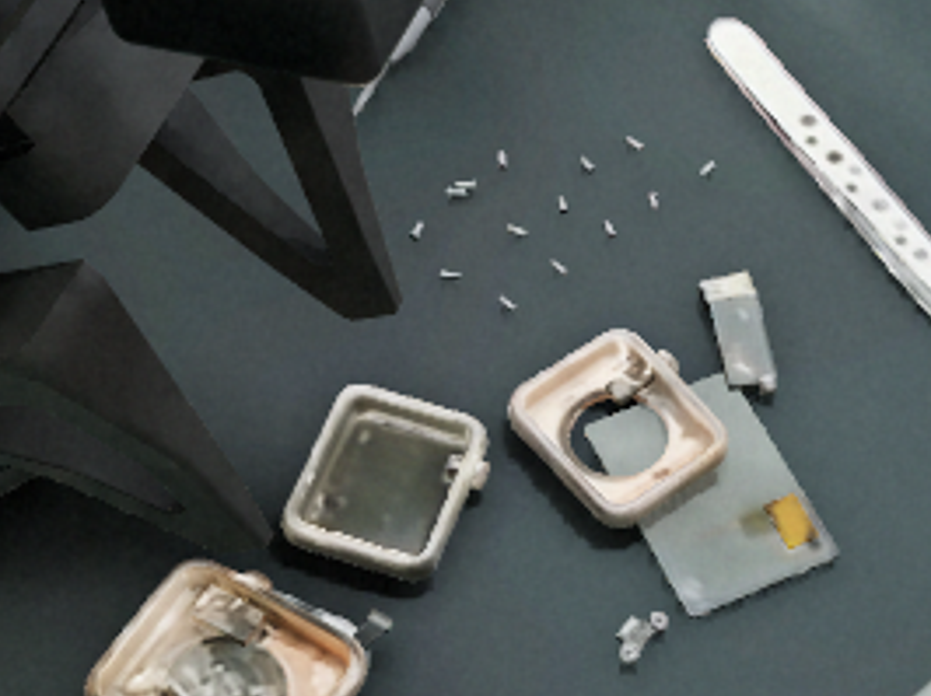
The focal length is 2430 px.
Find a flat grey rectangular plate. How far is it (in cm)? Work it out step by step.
Pixel: (701, 554)
Opposite edges: (644, 542), (783, 458)
Apparent span = sqrt((783 - 644)**2 + (542 - 458)**2) = 162 px
Real span ~ 3.5 cm
Distance from the camera = focal length * real span / apparent span = 2430 * 3.5 / 162 = 52.5 cm
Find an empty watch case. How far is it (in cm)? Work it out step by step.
Pixel: (358, 470)
Opposite edges: (311, 447), (457, 515)
Apparent span = sqrt((457 - 311)**2 + (515 - 447)**2) = 161 px
Real span ~ 3.3 cm
Distance from the camera = focal length * real span / apparent span = 2430 * 3.3 / 161 = 49.8 cm
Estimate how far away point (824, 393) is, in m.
0.52
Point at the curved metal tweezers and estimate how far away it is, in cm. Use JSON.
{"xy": [894, 229], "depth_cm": 53.3}
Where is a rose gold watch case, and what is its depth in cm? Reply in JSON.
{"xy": [190, 680], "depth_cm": 45.8}
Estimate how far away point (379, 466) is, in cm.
49.7
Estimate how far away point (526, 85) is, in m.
0.56
